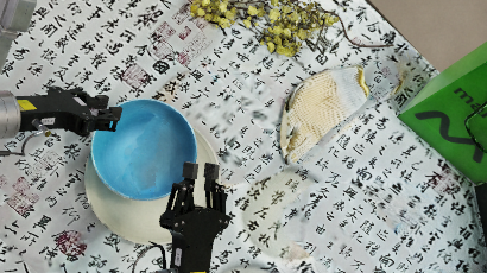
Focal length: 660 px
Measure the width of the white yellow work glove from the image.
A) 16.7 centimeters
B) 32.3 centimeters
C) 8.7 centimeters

C

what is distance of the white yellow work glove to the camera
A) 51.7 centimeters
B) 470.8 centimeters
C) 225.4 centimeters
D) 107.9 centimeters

D

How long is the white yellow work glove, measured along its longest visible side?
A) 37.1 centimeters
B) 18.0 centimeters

B

